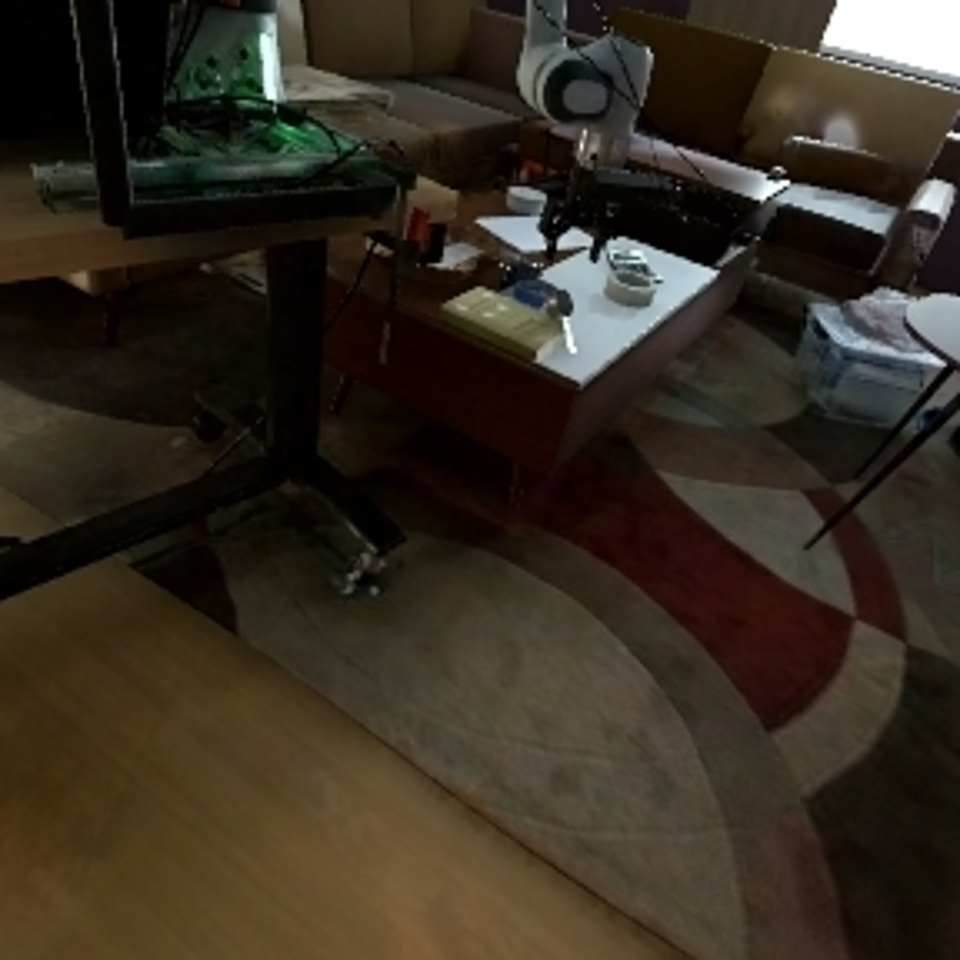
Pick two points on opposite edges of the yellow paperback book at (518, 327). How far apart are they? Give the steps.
Actual size ≈ 21.8 cm
Edge pixels: (453, 299), (559, 346)
Size in the image = √((559 - 453)² + (346 - 299)²) = 116 px
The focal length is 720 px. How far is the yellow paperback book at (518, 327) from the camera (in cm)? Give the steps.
Distance = focal length · actual size / size in the image = 720 · 21.8 / 116 = 135.3 cm
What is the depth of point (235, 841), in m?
0.953
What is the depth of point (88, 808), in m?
0.954
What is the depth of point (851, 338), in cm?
212.3
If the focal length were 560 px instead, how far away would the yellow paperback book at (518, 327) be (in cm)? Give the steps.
Distance = focal length · actual size / size in the image = 560 · 21.8 / 116 = 105.2 cm
